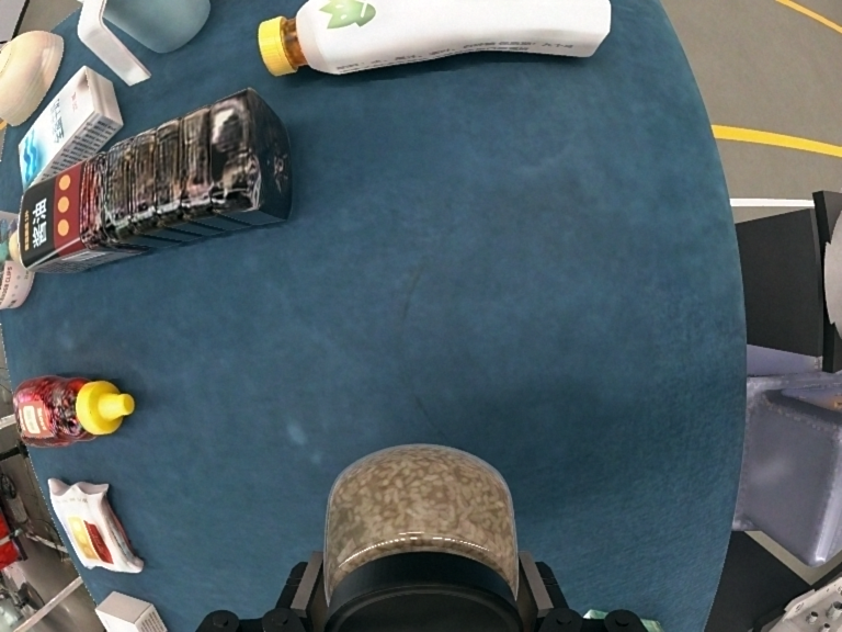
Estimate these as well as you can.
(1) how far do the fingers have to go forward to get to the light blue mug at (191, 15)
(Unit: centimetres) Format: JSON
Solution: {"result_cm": 9.2}
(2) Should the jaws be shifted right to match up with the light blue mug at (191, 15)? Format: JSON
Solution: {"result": false}
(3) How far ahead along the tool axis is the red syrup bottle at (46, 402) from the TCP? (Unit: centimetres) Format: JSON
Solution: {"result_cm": 7.5}
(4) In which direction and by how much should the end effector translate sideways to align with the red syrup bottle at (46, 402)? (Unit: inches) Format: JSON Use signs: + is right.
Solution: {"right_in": -11.9}
